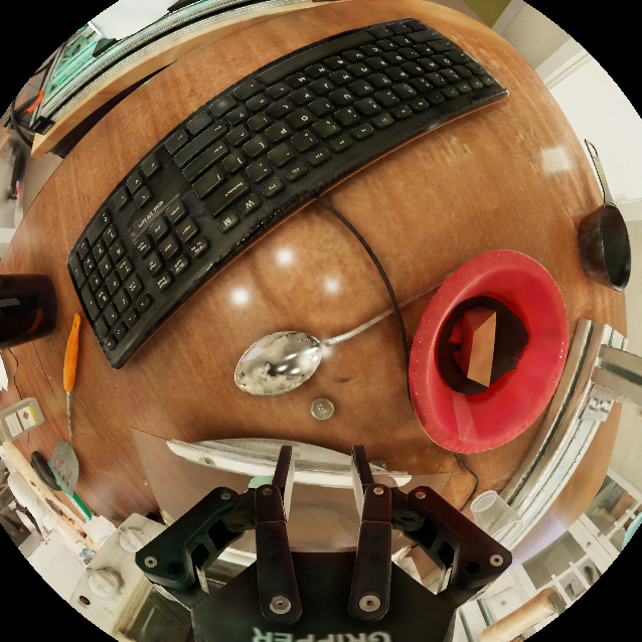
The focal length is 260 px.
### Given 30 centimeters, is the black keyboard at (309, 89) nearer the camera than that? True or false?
true

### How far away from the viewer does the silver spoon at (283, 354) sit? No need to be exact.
19 centimeters

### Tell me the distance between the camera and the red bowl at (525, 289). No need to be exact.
15 centimeters

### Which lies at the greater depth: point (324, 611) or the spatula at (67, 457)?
the spatula at (67, 457)

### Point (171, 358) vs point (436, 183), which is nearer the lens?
point (436, 183)

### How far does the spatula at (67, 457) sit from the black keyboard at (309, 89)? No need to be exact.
53 centimeters

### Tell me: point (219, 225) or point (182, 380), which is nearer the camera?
point (219, 225)

